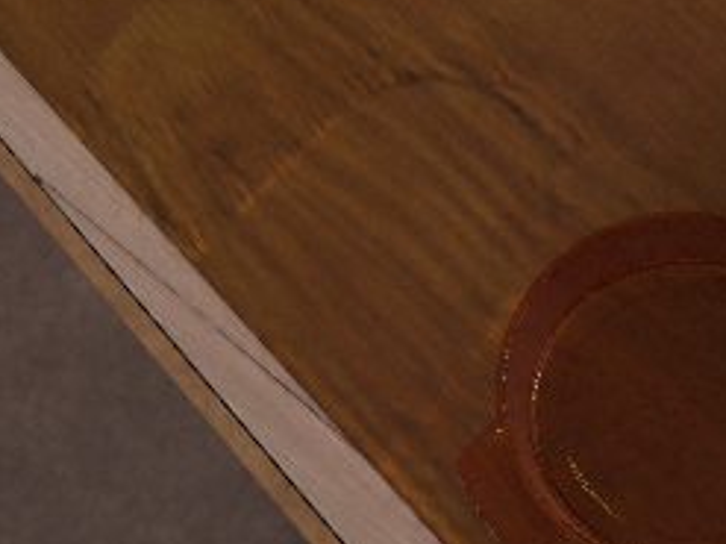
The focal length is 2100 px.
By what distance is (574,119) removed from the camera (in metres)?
0.550

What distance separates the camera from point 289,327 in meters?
0.553

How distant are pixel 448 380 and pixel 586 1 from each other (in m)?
0.105

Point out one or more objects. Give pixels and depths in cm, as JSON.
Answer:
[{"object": "reddish-brown pot", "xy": [683, 421], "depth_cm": 52.7}]

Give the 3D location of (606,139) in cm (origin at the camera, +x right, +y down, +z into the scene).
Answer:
(6.2, -3.4, 54.8)

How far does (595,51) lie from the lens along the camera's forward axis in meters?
0.553

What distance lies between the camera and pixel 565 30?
1.822ft

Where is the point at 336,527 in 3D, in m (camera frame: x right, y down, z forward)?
(-0.005, 0.043, 0.358)

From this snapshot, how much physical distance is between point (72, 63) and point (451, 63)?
4.16 inches

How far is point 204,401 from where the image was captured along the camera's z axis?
0.373 metres

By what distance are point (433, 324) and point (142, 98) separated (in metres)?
0.103

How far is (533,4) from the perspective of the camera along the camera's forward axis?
0.558 meters

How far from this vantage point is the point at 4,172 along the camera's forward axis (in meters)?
0.400

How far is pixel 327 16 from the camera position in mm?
568
